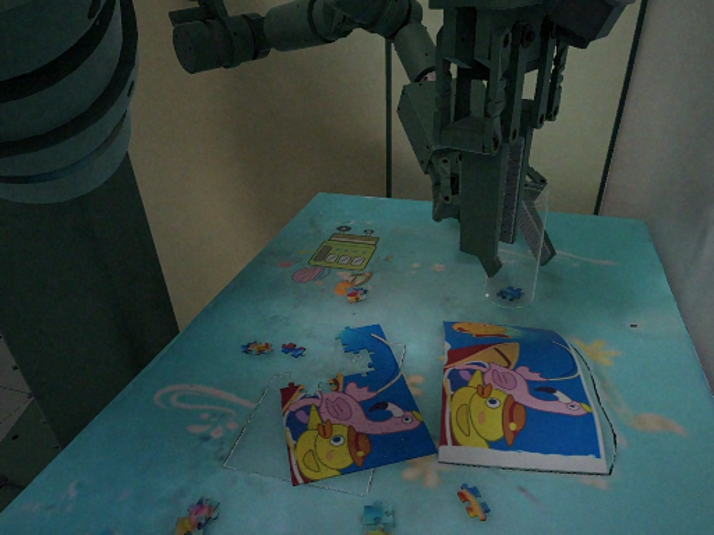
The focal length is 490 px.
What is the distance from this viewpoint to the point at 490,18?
21.1 cm

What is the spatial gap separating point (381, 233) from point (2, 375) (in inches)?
59.50

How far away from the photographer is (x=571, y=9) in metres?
0.22

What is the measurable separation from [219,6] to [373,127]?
0.39 metres

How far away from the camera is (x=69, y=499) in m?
0.33

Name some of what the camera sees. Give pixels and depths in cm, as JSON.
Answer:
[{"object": "curled picture card", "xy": [485, 385], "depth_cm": 37.0}, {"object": "partly built jigsaw puzzle", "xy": [354, 411], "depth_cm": 37.6}]

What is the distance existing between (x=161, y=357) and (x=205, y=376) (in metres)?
0.06

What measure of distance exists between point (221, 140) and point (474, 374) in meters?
0.96

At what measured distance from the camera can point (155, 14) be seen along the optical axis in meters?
1.05

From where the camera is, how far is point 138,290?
1.940ft

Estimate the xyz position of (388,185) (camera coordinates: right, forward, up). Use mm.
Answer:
(69, 1088, 180)

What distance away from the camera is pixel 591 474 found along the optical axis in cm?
32.3

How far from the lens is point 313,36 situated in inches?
25.81

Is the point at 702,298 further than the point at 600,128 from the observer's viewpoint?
No

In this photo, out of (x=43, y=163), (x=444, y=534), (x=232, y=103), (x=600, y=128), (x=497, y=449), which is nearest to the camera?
(x=43, y=163)

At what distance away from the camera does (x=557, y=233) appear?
61.6 centimetres

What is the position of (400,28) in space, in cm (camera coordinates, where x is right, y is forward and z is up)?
(5.3, 59.9, 29.0)

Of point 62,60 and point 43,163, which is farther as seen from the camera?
point 43,163
